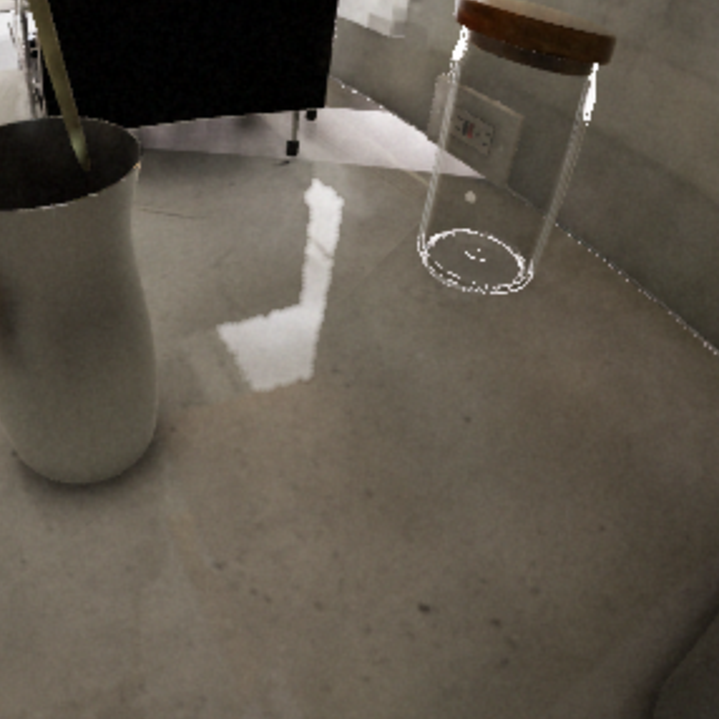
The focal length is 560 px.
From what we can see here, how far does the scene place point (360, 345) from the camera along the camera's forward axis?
370 millimetres

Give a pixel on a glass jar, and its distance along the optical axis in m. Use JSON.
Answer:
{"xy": [476, 184], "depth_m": 0.377}

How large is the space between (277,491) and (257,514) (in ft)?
0.056

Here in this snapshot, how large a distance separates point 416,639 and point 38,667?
0.161 metres

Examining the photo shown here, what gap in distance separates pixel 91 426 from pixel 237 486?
8.4 cm

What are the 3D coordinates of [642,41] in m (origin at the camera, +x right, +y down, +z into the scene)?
(0.259, -0.245, 0.391)

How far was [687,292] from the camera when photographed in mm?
445

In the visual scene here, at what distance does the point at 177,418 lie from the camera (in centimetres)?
29.9

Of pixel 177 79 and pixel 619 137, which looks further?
pixel 619 137

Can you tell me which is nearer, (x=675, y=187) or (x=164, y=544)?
(x=164, y=544)

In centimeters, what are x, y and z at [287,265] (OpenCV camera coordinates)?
(-5.4, -7.1, 41.8)

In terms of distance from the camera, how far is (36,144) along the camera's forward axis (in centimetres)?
19.8

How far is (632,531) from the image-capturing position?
29.9 cm

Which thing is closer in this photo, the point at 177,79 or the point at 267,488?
the point at 267,488

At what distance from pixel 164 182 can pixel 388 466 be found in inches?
13.35

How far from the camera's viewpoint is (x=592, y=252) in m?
0.516

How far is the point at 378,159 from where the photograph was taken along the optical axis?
58.3 cm

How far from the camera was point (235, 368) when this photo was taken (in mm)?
335

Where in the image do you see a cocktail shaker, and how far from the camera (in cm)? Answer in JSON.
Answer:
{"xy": [91, 423], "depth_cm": 22.1}
